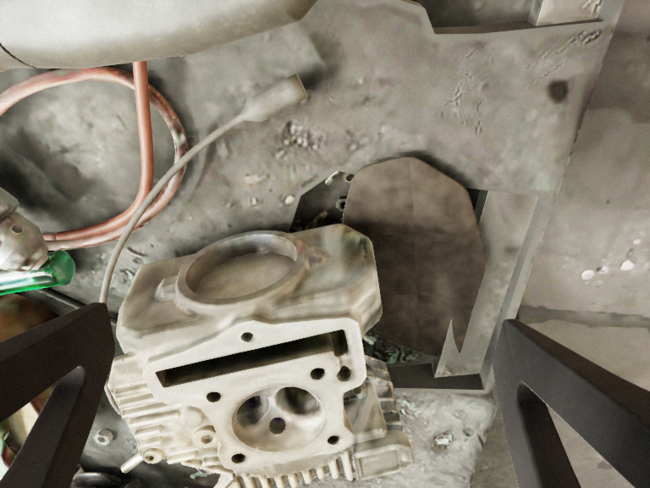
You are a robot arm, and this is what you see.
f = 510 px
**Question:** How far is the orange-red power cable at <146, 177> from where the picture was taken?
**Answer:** ~26.2 cm

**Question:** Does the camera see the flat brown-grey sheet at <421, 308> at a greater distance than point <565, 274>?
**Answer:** no

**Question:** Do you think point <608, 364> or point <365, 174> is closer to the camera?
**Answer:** point <365, 174>

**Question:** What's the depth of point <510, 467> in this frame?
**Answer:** ~174.6 cm

